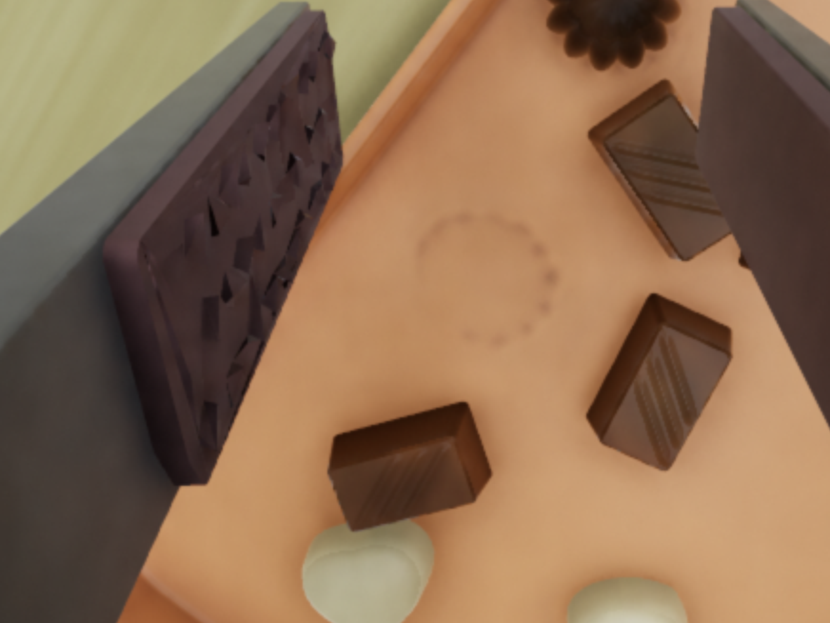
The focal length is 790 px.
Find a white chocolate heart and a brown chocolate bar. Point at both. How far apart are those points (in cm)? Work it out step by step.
White chocolate heart: pixel (356, 595), depth ≈ 19.7 cm
Brown chocolate bar: pixel (665, 410), depth ≈ 18.0 cm
Offset across the image ≈ 8.9 cm
Depth offset = 19.7 − 18.0 = 1.7 cm
Distance = √(offset across the image² + depth offset²) = √(8.9² + 1.7²) = 9.1 cm
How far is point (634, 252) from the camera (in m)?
0.188
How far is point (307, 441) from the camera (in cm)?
20.5
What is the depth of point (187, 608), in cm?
21.7
